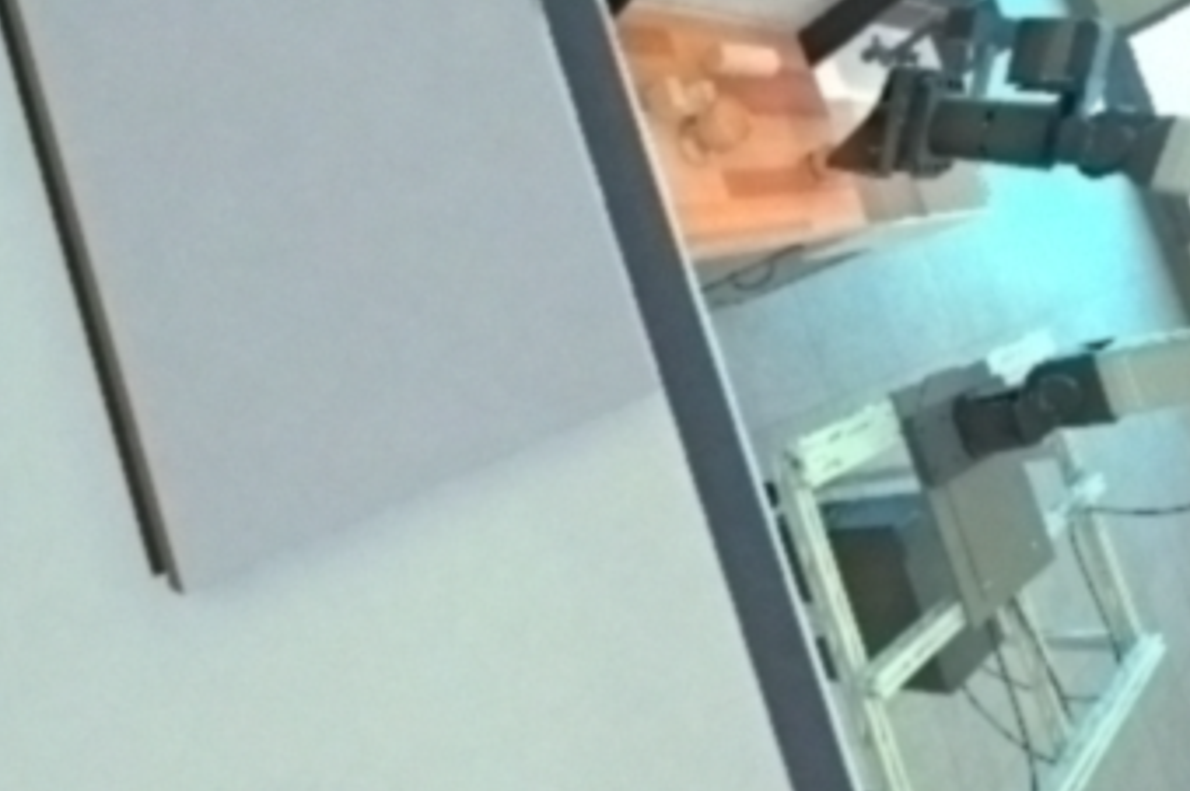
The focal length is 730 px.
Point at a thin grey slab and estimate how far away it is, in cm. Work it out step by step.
Position in the image: (344, 197)
Edge pixels: (38, 167), (538, 28)
Apparent size = sqrt((538 - 38)^2 + (167 - 28)^2) = 519 px
True size ≈ 21.9 cm
Depth = focal length * true size / apparent size = 730 * 21.9 / 519 = 30.8 cm
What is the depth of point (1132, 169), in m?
0.561
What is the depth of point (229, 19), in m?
0.280
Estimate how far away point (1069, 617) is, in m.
1.983
